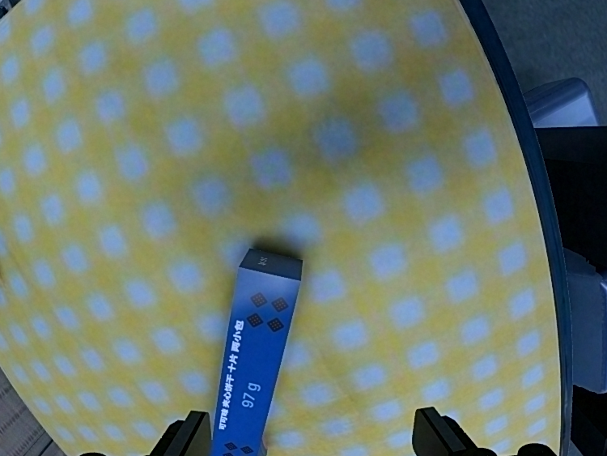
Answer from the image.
Give the depth of the blue cookie box at column 235, row 447 relative to the camera. In metres, please. No need to be exact.
~0.27 m

Relative to the gripper, how far over to the left or right is the surface at column 454, row 203 (metres)? No need to be exact.
right by 0.13 m

Check whether the surface at column 120, row 377 sits less than 0.2 m away from the jaw tips. (Y/N)
N

How much reach is still needed along the approach axis to get level with the surface at column 454, row 203 (metres)? No need to be exact.
~0.15 m

Along the tool's pointing axis, how far past the tip is the surface at column 406, row 43 (metres)? No need to be exact.
~0.12 m

vertical gripper-frame offset to the blue cookie box at column 235, row 447 (metres)? No need to be exact.
down by 0.13 m

Should you shift left or right to be lined up with the blue cookie box at column 235, row 447?
left

